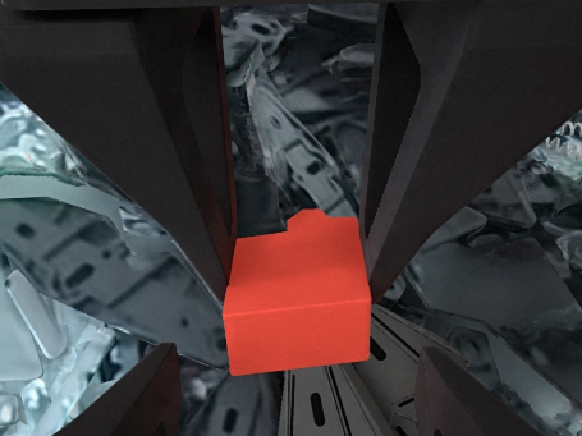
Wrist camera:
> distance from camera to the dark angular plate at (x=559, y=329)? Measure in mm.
approximately 211 mm
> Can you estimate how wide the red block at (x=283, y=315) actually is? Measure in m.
approximately 0.029 m
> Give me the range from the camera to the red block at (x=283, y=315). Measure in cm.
approximately 11.0 cm
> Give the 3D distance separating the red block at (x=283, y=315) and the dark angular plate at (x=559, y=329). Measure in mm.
approximately 151 mm
